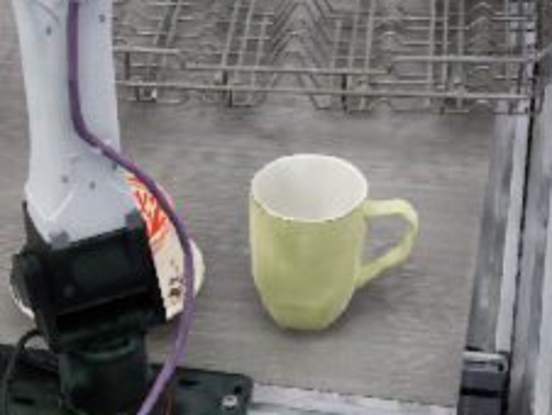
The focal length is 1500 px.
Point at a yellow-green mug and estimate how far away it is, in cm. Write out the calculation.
Pixel: (311, 203)
Edges: (261, 169), (362, 285)
Size in pixels = √((362 - 261)² + (285 - 169)²) = 154 px
Actual size ≈ 11.5 cm
Depth = focal length · actual size / size in pixels = 1500 · 11.5 / 154 = 112.0 cm
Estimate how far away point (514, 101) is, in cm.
124.8
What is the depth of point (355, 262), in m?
1.088
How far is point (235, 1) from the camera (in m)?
1.499
